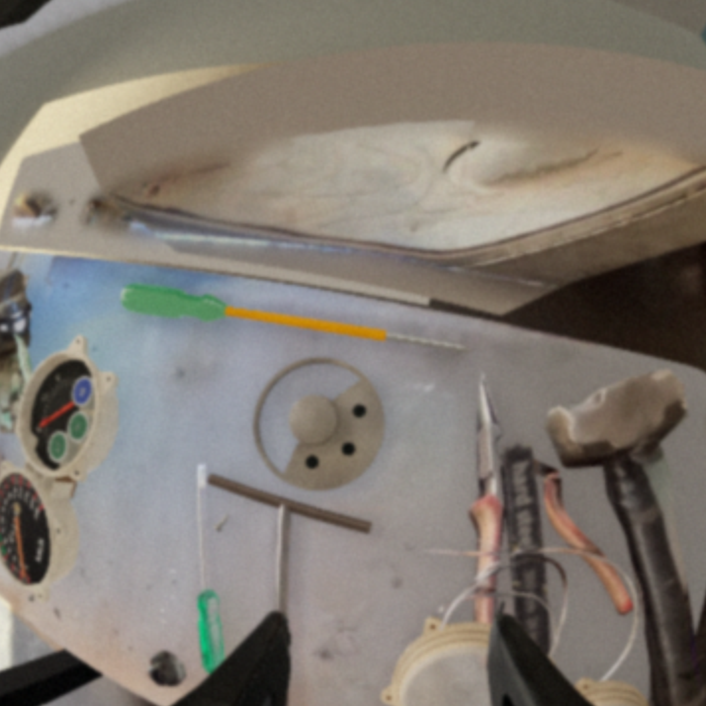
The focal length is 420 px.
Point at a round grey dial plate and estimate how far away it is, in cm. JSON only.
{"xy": [317, 428], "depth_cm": 25.3}
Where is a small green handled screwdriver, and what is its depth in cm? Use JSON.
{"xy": [208, 651], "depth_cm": 20.1}
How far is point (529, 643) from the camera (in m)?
0.069
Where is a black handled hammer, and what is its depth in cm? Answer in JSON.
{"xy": [635, 414], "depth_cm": 23.8}
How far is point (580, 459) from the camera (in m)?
0.246
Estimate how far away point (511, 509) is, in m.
0.243
